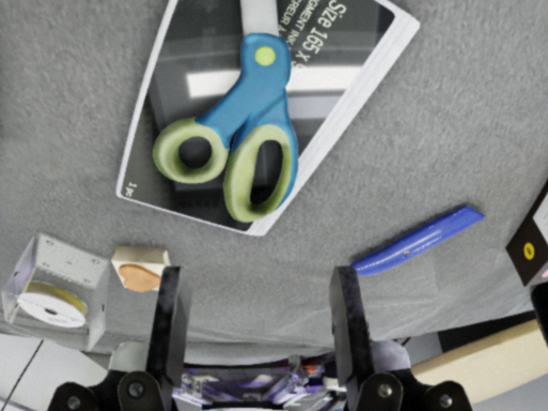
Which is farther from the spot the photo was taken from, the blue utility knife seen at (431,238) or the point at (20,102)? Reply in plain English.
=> Between the blue utility knife seen at (431,238) and the point at (20,102), the more distant from the lens is the blue utility knife seen at (431,238).
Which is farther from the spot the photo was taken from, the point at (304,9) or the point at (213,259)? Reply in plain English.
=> Between the point at (304,9) and the point at (213,259), the more distant from the lens is the point at (213,259).
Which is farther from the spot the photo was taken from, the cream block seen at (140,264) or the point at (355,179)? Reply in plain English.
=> Between the cream block seen at (140,264) and the point at (355,179), the more distant from the lens is the cream block seen at (140,264).
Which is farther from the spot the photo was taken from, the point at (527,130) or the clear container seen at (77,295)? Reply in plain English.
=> Between the point at (527,130) and the clear container seen at (77,295), the more distant from the lens is the clear container seen at (77,295).
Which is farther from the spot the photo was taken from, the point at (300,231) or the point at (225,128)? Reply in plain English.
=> Between the point at (300,231) and the point at (225,128), the more distant from the lens is the point at (300,231).
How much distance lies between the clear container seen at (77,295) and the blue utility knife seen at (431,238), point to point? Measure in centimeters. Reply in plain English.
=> Going straight from the clear container seen at (77,295) to the blue utility knife seen at (431,238) covers 32.2 cm.
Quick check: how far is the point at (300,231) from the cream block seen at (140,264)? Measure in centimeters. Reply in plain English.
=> The segment joining the point at (300,231) and the cream block seen at (140,264) has a length of 14.7 cm.
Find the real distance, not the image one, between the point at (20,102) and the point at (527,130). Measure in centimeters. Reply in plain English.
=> Taking depth into account, the point at (20,102) and the point at (527,130) are 37.7 cm apart.
